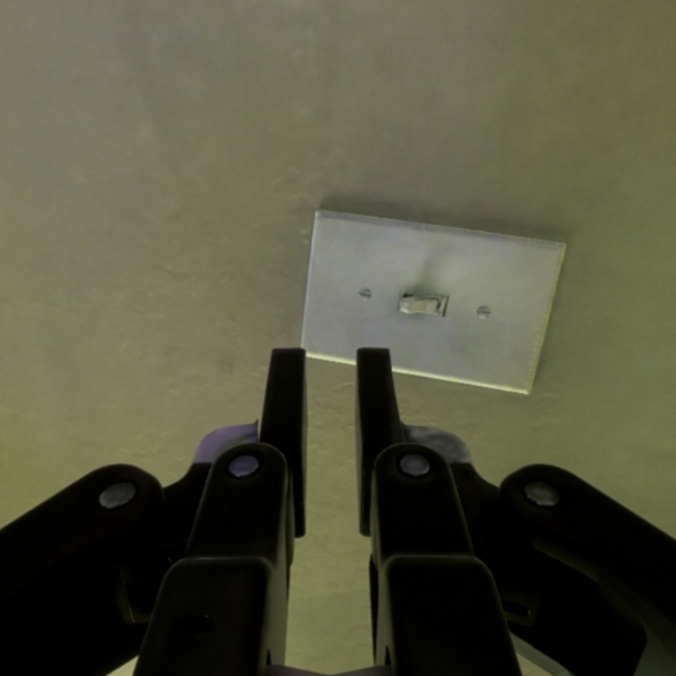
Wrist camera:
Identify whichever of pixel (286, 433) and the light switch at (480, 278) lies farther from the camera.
The light switch at (480, 278).
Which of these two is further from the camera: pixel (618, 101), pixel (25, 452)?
Pixel (25, 452).
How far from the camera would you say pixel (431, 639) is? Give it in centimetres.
5.6cm.
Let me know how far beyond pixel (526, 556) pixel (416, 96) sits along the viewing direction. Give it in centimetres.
18.3cm.
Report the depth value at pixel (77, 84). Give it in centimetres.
28.7cm.
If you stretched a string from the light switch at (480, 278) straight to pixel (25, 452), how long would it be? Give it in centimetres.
31.0cm.
